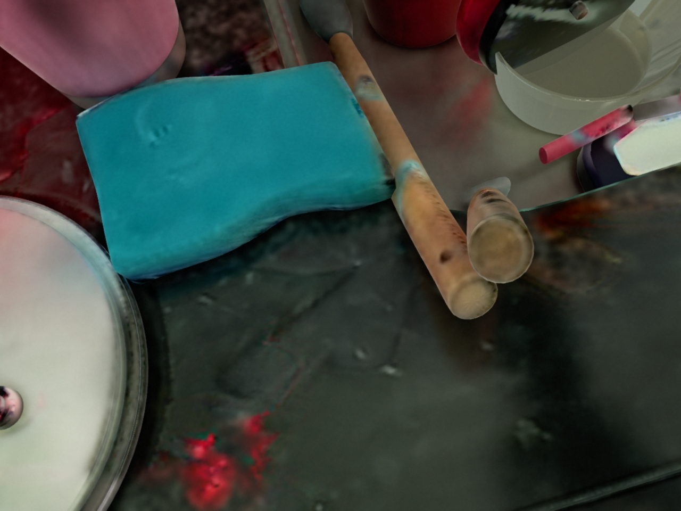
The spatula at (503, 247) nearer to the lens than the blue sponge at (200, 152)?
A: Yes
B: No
A
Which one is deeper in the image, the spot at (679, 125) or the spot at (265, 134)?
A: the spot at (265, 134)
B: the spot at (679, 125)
B
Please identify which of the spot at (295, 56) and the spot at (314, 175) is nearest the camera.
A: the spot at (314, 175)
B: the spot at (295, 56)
A
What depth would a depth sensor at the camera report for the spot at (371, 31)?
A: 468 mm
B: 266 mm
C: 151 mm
A
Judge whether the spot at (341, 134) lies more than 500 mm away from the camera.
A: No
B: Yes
A
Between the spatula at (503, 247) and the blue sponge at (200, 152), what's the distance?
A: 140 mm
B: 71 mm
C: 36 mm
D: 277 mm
A
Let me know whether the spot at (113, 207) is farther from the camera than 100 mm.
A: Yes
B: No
A
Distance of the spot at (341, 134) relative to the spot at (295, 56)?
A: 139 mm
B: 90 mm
B
